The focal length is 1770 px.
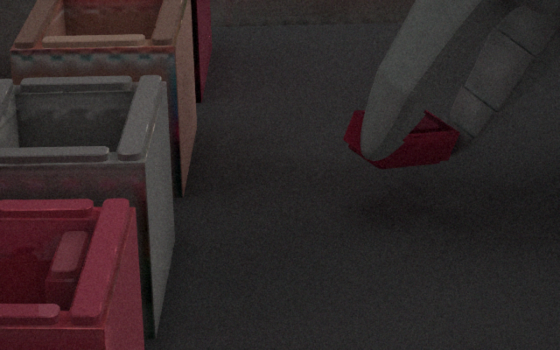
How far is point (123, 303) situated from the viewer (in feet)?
1.24

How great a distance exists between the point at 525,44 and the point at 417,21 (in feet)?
0.16

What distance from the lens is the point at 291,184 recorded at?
53.5 cm

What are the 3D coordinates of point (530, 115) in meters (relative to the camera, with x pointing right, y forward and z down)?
(0.083, 0.586, -0.020)

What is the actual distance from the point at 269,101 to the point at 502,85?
11.6 cm

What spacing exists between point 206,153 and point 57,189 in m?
0.14

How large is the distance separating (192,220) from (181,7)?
2.91 inches

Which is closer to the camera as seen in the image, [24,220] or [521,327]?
[24,220]

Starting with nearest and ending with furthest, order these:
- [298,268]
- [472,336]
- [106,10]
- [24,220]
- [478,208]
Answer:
[24,220] < [472,336] < [298,268] < [478,208] < [106,10]

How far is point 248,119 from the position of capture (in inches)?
23.23

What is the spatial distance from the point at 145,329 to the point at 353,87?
19.8 centimetres

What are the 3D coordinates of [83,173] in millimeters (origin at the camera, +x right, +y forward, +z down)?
(-47, 425, 0)

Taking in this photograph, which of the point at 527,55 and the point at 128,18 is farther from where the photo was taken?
the point at 128,18

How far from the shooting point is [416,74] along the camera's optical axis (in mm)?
473

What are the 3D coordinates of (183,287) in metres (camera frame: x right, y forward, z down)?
(-0.026, 0.469, 0.030)

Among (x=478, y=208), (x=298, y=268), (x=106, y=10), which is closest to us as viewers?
(x=298, y=268)

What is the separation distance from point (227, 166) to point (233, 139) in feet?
0.08

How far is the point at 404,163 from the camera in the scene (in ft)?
1.66

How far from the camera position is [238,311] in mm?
454

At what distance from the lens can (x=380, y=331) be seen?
44.2 centimetres

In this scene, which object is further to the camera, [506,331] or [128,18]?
[128,18]

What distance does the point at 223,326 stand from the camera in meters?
0.45

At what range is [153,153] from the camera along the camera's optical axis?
444mm
